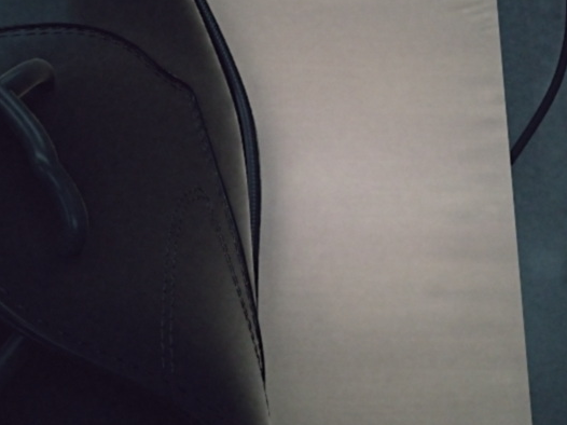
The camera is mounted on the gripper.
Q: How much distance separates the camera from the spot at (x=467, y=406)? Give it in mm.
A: Approx. 200 millimetres.
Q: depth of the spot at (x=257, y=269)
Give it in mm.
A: Approx. 168 millimetres.
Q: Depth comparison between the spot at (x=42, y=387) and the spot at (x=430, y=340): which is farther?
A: The spot at (x=430, y=340).
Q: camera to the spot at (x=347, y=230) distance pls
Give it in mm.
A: Approx. 211 millimetres.
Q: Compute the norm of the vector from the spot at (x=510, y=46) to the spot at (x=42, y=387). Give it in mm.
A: Approx. 1074 millimetres.
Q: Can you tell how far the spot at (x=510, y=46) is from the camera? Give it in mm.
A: Approx. 1033 millimetres.
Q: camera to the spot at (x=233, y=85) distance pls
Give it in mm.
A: Approx. 182 millimetres.
